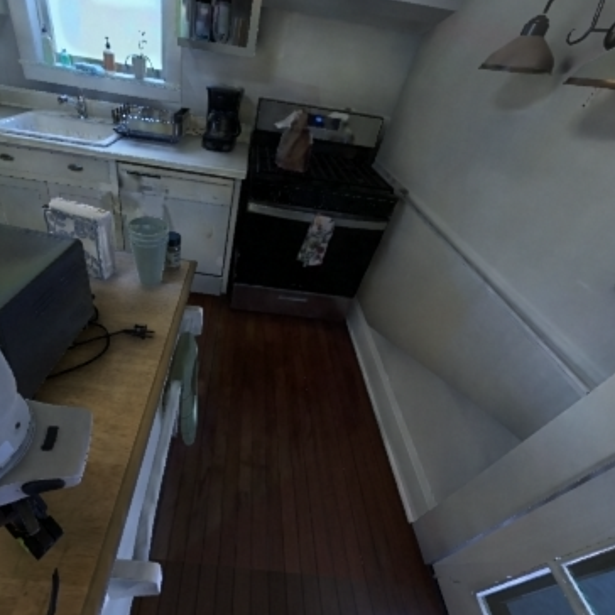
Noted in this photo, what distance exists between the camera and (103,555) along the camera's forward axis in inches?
15.00

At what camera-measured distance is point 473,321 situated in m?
1.298

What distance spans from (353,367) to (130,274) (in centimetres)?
151.2

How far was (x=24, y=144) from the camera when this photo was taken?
3.802ft

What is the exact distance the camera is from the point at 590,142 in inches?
37.96

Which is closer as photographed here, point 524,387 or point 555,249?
point 555,249

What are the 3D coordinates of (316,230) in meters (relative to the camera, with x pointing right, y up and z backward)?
(0.006, 0.433, -1.653)

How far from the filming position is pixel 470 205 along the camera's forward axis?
134.4 centimetres

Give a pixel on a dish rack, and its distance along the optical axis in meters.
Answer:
(159, 130), 1.475 meters

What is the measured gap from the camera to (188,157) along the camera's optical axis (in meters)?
1.455

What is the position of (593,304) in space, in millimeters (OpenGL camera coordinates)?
(654, 33, -951)

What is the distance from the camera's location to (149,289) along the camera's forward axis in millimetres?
715

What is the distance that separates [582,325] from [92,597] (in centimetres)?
113.0

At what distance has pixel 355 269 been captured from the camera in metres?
1.940

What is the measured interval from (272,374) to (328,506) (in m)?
0.626

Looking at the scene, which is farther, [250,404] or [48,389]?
[250,404]

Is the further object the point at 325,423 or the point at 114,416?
the point at 325,423

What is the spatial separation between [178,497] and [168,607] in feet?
0.954
